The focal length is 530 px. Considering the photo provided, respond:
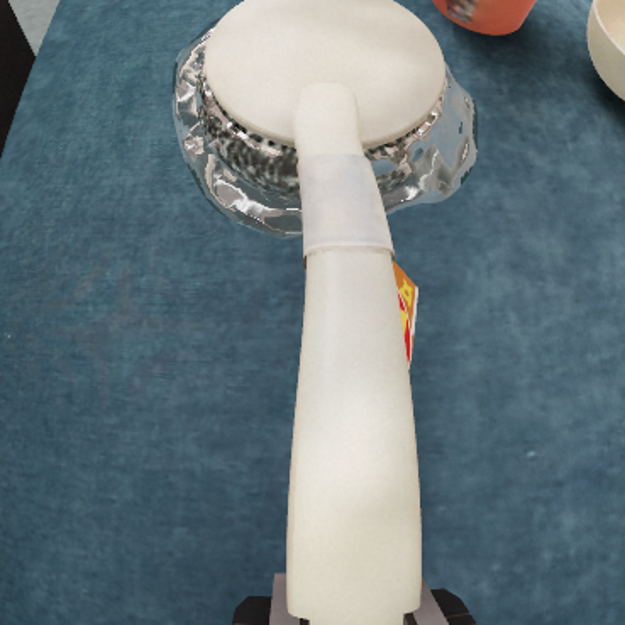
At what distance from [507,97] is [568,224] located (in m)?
0.11

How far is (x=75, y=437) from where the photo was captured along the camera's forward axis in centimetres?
26.3

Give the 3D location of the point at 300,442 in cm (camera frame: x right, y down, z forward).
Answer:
(-0.2, 2.2, 8.8)

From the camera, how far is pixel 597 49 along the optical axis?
32.1 centimetres

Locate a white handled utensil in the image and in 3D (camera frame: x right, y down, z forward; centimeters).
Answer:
(387, 112), at (2.0, -5.2, 12.9)

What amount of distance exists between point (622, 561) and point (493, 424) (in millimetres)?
121

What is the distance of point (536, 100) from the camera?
1.143ft

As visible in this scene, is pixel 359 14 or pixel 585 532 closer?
pixel 359 14

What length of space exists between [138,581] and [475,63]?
1.343ft

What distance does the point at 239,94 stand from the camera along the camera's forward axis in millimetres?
130

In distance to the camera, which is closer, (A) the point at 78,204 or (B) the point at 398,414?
(B) the point at 398,414

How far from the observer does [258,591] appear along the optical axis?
0.24m

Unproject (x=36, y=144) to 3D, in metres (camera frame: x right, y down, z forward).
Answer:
(-0.194, -0.114, 0.321)

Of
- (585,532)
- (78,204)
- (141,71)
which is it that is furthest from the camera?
(141,71)

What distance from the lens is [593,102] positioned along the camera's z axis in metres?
0.35

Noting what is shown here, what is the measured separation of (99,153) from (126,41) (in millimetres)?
110

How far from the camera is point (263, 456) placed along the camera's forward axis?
0.27 metres

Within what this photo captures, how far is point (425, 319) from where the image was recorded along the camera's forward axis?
0.958 feet
